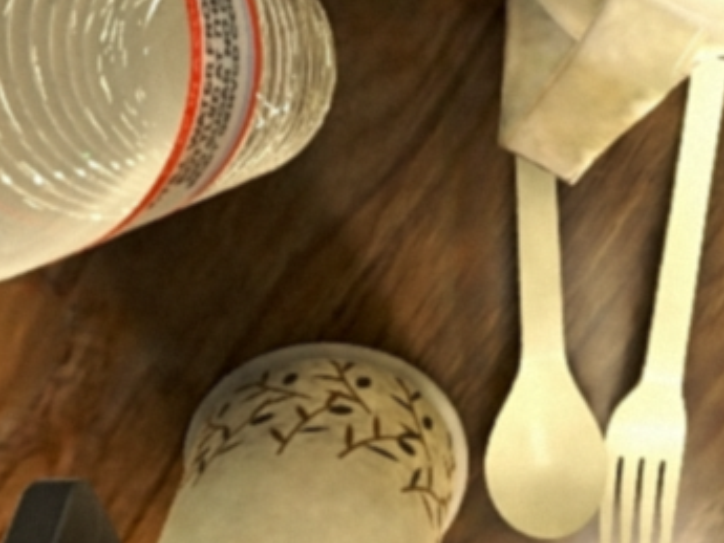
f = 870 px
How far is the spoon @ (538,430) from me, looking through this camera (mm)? 264 mm
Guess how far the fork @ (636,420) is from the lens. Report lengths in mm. 259 mm
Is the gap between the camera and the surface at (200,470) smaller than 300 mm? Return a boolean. True
